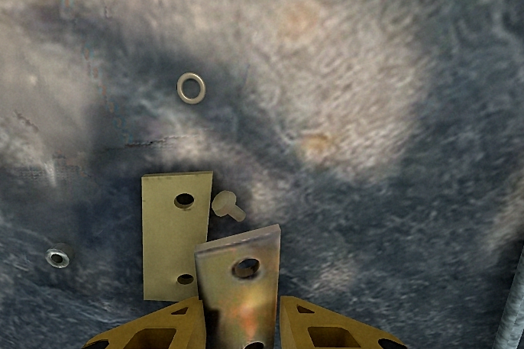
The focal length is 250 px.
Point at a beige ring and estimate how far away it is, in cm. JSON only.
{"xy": [190, 101], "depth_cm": 8.6}
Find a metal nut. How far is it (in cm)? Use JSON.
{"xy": [62, 258], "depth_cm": 11.6}
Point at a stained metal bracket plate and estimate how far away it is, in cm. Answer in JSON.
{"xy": [242, 311], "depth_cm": 8.8}
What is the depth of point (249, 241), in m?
0.075
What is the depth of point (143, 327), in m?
0.068
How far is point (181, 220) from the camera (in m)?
0.103
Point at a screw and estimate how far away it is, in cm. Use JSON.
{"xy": [227, 206], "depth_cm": 9.3}
